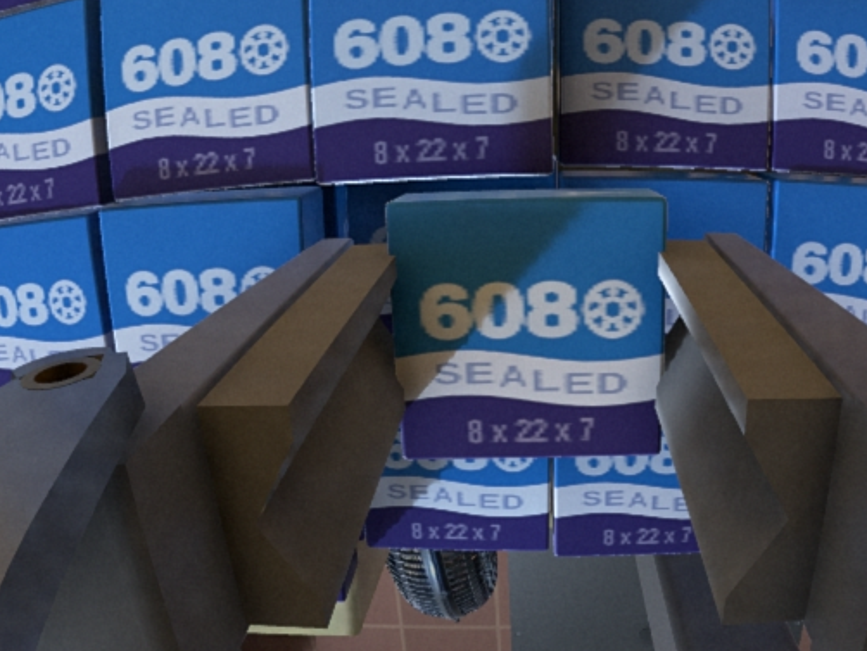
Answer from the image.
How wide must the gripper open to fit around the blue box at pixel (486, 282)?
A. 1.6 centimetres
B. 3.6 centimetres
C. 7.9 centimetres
B
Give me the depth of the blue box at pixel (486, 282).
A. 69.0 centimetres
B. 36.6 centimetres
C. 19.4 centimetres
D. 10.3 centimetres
D
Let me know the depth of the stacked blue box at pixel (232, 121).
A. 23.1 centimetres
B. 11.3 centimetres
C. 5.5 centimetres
B
